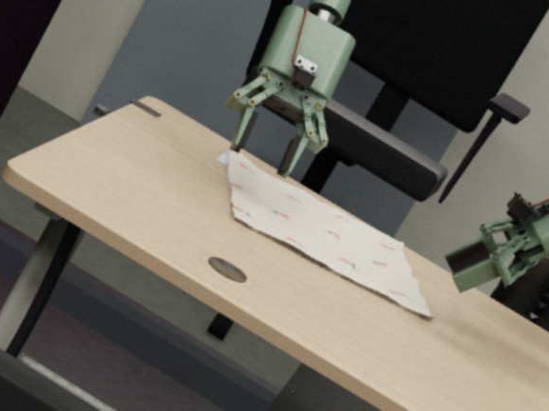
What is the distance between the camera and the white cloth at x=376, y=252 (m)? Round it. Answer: 2.1
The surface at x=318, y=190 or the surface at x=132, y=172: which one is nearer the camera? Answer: surface at x=132, y=172
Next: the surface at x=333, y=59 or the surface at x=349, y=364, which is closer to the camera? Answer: surface at x=349, y=364
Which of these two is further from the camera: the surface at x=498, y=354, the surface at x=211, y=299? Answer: surface at x=498, y=354
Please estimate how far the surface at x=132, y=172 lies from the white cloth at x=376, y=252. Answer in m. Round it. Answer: 0.4
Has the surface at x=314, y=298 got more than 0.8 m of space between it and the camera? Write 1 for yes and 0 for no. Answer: 1
